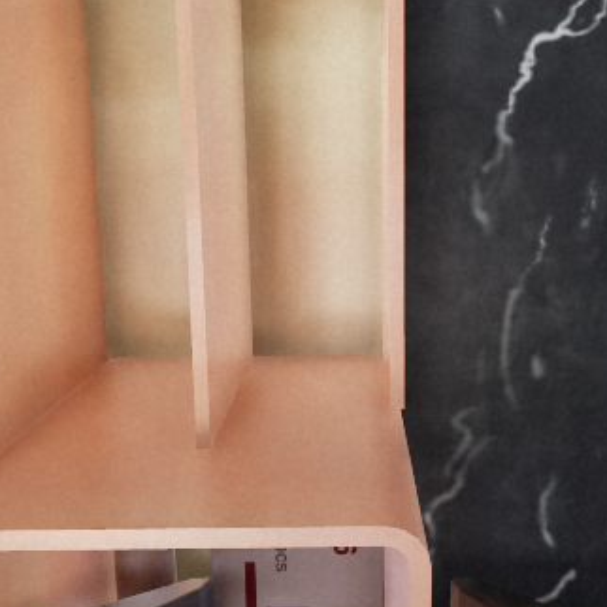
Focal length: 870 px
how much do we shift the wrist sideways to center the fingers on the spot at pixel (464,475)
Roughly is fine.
Right: 3 cm.
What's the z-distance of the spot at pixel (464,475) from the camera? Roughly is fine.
19 cm.
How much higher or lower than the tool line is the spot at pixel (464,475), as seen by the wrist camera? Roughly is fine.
Up: 2 cm.
